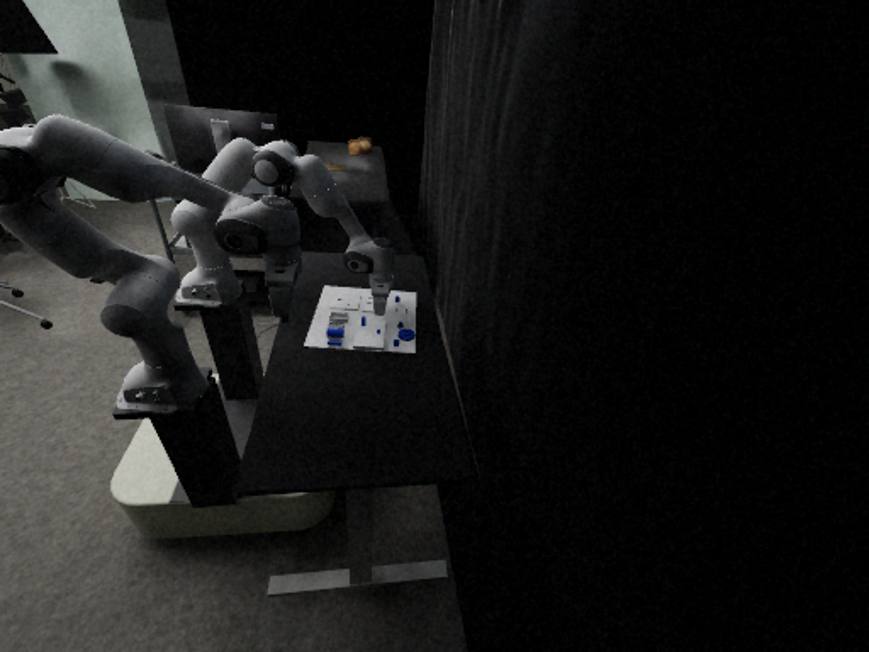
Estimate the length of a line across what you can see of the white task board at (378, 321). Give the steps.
Real span ≈ 38.1 cm
Endpoints: (314, 316), (415, 324)
Span in pixels = √((415 − 314)² + (324 − 316)²) = 101 px
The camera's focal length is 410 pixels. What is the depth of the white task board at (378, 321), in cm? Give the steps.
Depth = focal length × real span ÷ span in pixels = 410 × 38.1 ÷ 101 = 154.7 cm
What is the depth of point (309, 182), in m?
1.273
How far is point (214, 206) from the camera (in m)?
0.969
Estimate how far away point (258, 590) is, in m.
1.538
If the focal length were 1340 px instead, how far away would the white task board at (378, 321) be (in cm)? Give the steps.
Depth = focal length × real span ÷ span in pixels = 1340 × 38.1 ÷ 101 = 505.5 cm
